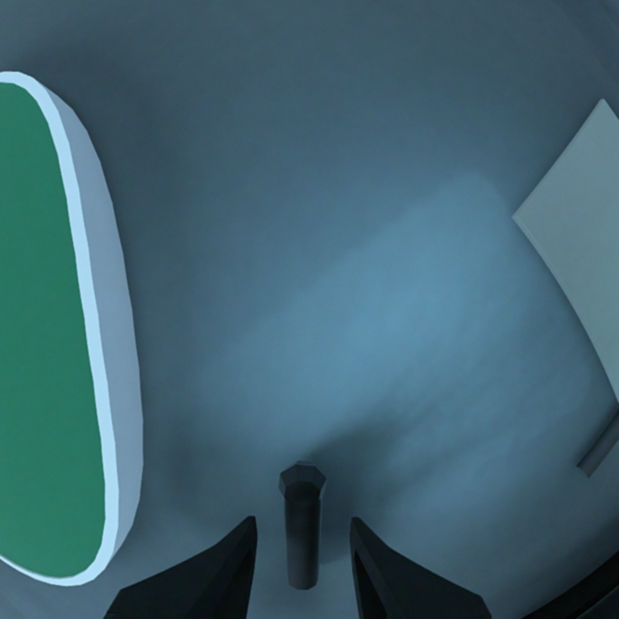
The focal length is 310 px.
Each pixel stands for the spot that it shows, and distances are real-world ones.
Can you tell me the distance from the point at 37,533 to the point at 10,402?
0.096m

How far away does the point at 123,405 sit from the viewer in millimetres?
103

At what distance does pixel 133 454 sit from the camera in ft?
0.361

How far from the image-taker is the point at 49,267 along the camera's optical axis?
0.302ft

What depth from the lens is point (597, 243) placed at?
0.110 metres

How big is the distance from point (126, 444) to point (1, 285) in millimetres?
94

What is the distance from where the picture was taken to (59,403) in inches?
3.77

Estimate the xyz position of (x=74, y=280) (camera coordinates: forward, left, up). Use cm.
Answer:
(9.3, 8.7, 1.1)

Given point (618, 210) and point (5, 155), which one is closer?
point (5, 155)

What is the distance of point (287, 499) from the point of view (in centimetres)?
10.3

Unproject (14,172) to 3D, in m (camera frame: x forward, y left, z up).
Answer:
(0.089, 0.138, 0.064)

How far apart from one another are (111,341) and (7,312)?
63mm

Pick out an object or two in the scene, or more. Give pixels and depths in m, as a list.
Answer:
- dark grey rod (595, 454): 0.110 m
- dark bolt (305, 488): 0.101 m

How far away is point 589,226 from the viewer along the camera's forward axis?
109 millimetres

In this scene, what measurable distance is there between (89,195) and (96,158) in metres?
0.030

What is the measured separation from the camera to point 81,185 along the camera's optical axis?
90mm
